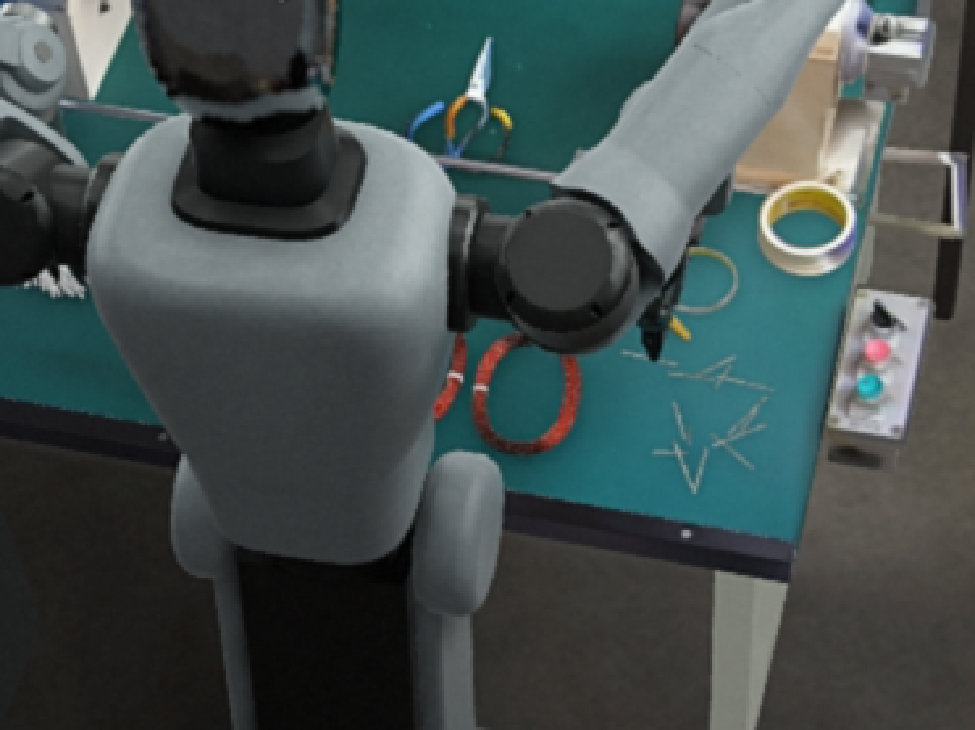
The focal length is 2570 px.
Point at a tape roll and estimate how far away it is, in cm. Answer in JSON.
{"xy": [823, 198], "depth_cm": 260.9}
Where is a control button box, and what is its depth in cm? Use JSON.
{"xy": [855, 439], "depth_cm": 245.3}
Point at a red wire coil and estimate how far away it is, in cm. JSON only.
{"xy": [563, 418], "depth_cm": 249.5}
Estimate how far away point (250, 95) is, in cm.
170.4
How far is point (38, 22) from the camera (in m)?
2.274
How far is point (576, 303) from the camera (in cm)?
184.5
